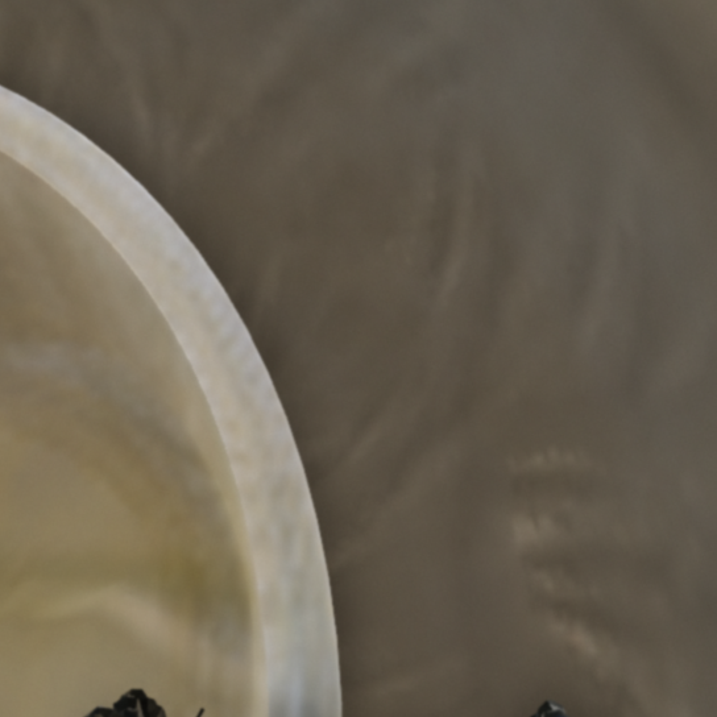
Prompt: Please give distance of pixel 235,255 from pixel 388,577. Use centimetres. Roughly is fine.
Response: Looks like 4 centimetres.

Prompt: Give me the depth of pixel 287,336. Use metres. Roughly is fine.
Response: Looks like 0.11 metres.

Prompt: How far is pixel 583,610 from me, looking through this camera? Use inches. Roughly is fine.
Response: Roughly 3 inches.

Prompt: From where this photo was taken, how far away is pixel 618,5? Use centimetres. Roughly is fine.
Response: 6 centimetres from the camera.

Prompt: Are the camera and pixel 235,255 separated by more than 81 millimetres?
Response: yep

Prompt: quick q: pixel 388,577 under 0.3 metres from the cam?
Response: yep

